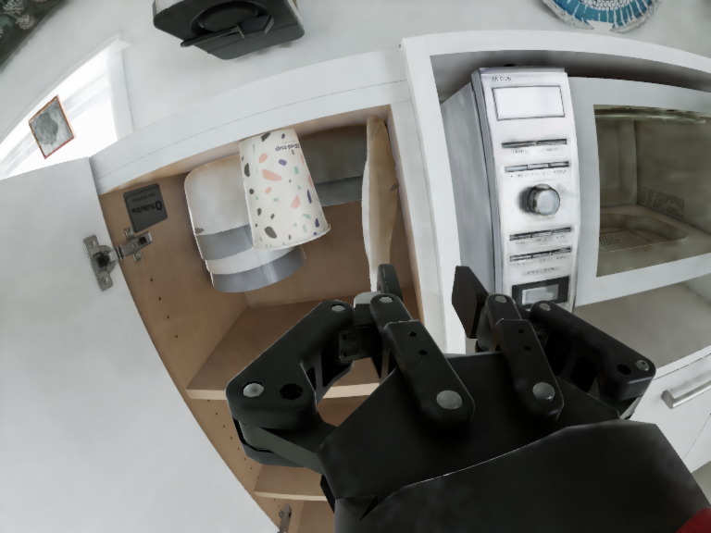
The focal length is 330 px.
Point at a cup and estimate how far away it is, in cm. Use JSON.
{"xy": [283, 211], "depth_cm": 30.3}
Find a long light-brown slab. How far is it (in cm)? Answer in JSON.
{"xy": [382, 227], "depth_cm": 44.2}
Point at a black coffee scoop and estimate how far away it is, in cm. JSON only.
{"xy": [254, 31], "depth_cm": 38.8}
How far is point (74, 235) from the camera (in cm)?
27.4
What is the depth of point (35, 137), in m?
0.620
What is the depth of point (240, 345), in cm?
52.6
